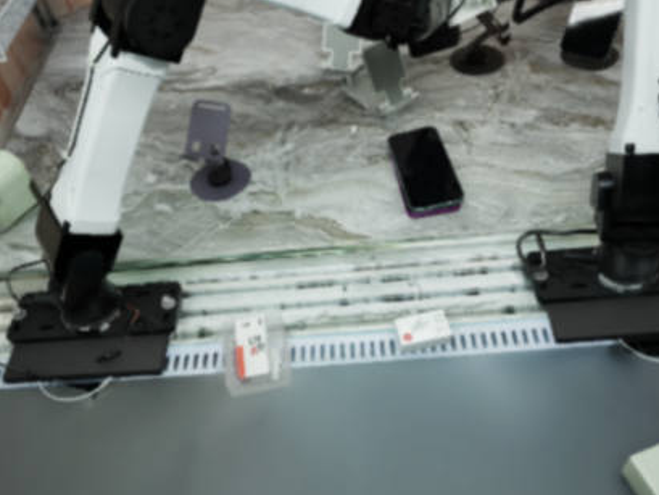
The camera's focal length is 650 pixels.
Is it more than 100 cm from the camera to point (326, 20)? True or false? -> false
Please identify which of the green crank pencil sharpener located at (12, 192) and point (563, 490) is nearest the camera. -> point (563, 490)
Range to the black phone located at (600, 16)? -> 95.0 cm
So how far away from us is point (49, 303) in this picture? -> 76.2 cm
